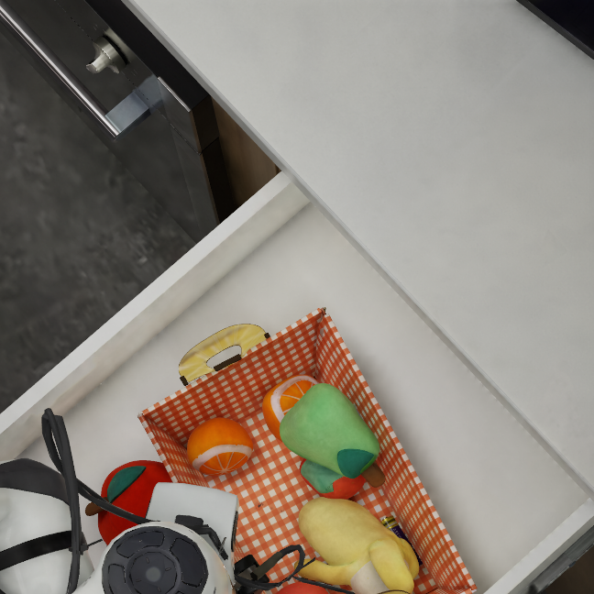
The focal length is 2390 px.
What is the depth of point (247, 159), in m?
2.233
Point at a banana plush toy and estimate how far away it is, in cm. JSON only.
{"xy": [359, 534], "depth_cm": 199.7}
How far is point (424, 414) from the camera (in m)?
2.077
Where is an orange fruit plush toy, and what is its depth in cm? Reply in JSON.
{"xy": [219, 453], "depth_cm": 202.2}
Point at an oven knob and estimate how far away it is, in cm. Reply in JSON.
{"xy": [108, 57], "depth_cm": 219.7}
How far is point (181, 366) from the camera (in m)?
1.997
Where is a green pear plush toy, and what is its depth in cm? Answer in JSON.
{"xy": [327, 412], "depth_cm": 197.6}
